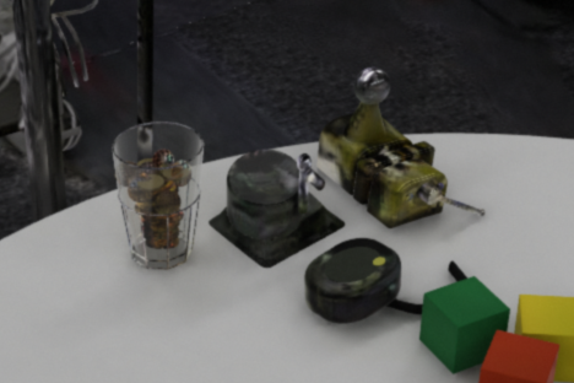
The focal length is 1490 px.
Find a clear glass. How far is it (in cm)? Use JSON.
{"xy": [157, 237], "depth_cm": 128.2}
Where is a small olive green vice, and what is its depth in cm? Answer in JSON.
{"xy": [359, 166], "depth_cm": 136.5}
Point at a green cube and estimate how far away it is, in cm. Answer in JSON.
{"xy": [465, 333], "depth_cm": 117.2}
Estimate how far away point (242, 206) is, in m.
1.320
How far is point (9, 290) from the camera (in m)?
1.295
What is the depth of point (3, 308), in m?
1.275
